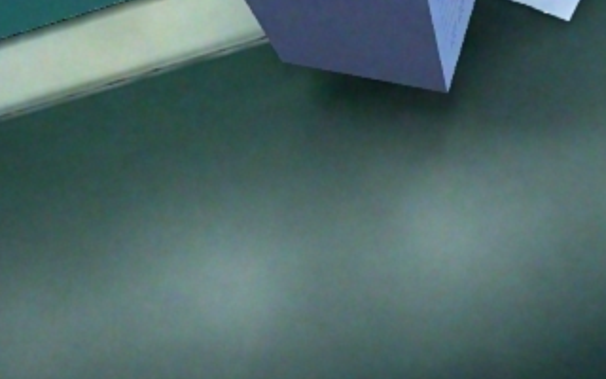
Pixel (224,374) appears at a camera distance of 0.28 metres.
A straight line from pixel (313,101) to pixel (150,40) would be 0.08 metres long.
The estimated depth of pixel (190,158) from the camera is 0.31 metres.
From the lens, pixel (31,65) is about 0.35 metres away.
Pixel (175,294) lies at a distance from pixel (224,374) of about 0.04 metres.
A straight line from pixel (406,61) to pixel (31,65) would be 0.19 metres long.
